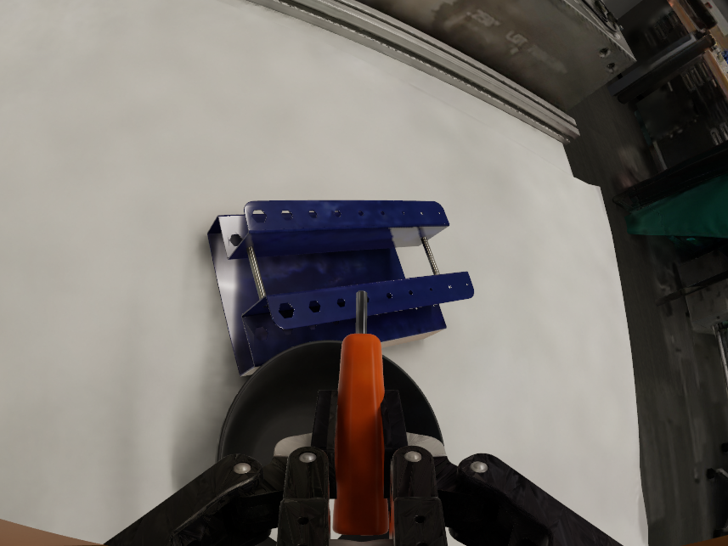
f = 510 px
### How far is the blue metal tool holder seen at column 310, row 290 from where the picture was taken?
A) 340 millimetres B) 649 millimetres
A) 340 millimetres

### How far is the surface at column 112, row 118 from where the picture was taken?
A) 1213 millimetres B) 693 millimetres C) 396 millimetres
C) 396 millimetres

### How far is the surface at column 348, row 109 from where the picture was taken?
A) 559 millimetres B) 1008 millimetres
A) 559 millimetres

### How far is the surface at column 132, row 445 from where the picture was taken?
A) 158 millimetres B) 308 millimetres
B) 308 millimetres

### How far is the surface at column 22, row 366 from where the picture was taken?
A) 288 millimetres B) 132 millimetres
A) 288 millimetres

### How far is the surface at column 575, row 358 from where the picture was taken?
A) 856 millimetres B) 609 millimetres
B) 609 millimetres

